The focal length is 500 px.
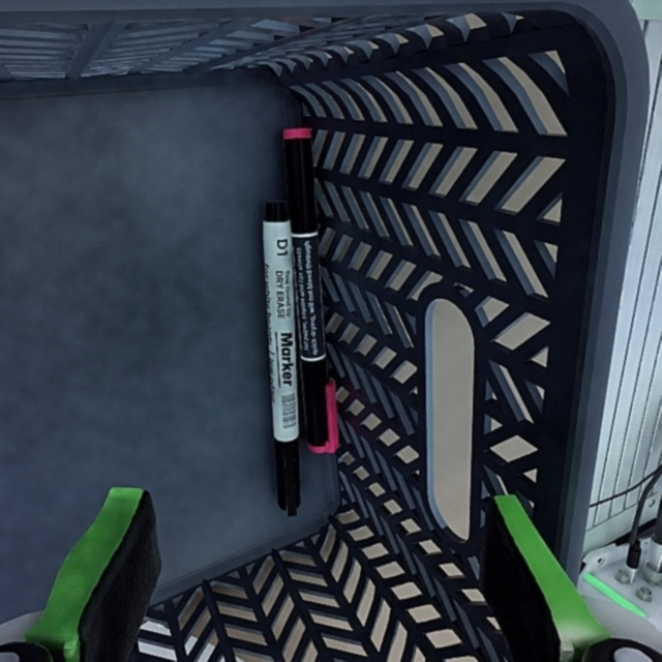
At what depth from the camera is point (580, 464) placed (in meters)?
0.11

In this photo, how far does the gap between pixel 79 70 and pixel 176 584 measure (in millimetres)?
207

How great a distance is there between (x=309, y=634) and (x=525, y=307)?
0.17 meters

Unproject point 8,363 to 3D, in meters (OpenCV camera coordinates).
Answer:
(-0.108, 0.011, 0.168)

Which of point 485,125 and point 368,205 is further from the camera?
point 368,205

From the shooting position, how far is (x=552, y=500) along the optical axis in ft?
0.40

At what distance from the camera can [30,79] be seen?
0.14 metres

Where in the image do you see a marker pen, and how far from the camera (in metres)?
[279,365], 0.200 metres

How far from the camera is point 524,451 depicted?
1.045 feet

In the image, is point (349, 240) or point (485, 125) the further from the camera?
point (349, 240)

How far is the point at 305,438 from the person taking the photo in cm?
23.4

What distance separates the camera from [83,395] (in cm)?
18.2

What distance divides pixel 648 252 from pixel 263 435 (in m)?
0.48

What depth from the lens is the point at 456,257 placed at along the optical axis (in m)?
0.13

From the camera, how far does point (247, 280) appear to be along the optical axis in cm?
19.6

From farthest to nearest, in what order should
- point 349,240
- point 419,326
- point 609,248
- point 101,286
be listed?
point 349,240, point 101,286, point 419,326, point 609,248

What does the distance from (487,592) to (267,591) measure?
144mm

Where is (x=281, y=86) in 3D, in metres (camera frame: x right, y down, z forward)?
(-0.017, -0.085, 0.174)
